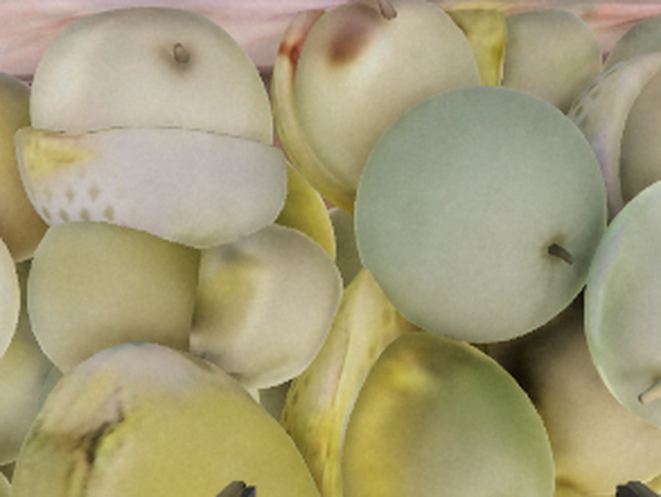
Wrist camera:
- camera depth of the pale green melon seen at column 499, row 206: 297 millimetres
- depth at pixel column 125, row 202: 315 millimetres
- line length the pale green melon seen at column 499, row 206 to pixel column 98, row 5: 165 millimetres
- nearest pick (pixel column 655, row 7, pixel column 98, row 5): pixel column 98, row 5
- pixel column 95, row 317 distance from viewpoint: 309 millimetres
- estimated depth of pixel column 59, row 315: 313 millimetres
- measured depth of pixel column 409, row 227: 309 millimetres
